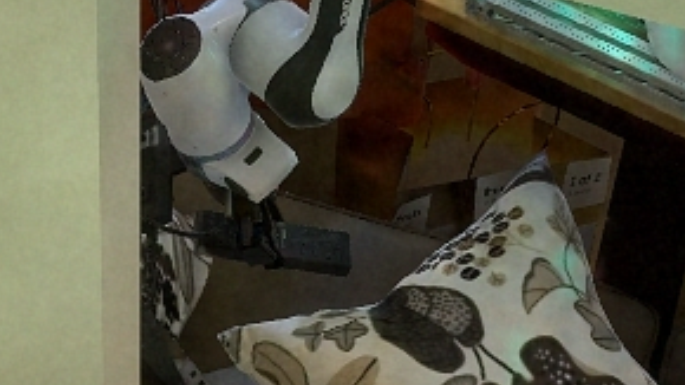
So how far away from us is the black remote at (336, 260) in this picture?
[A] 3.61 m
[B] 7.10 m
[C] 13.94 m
A
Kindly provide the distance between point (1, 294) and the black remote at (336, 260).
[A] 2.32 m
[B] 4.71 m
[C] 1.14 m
C
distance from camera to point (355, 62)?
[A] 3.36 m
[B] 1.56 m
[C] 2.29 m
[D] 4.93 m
A
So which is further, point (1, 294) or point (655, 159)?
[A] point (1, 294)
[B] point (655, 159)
B
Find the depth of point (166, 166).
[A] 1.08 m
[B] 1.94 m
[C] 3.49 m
C
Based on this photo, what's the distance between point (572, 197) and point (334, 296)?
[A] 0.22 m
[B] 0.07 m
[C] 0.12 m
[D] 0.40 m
D
